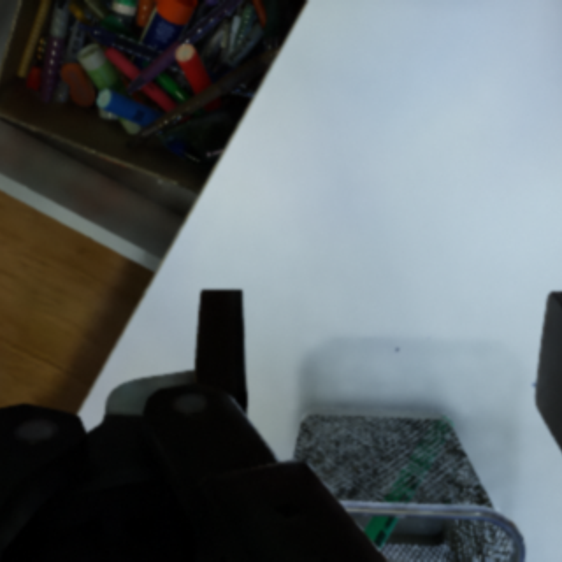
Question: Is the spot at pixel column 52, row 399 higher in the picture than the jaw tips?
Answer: no

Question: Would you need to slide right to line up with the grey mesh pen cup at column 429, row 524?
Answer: yes

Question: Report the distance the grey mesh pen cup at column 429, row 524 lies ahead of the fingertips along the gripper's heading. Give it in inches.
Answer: 10.2 inches

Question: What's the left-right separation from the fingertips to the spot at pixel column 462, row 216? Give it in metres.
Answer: 0.077 metres to the right

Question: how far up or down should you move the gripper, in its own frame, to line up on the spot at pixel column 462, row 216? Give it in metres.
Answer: 0.066 metres down

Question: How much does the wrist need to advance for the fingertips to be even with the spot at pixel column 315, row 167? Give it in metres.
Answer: 0.274 metres

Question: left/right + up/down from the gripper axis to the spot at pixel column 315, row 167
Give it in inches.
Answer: 0.5 inches to the right / 1.8 inches down

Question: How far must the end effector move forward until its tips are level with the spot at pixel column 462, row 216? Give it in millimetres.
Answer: 266 millimetres

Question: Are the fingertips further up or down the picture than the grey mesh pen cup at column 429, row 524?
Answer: up

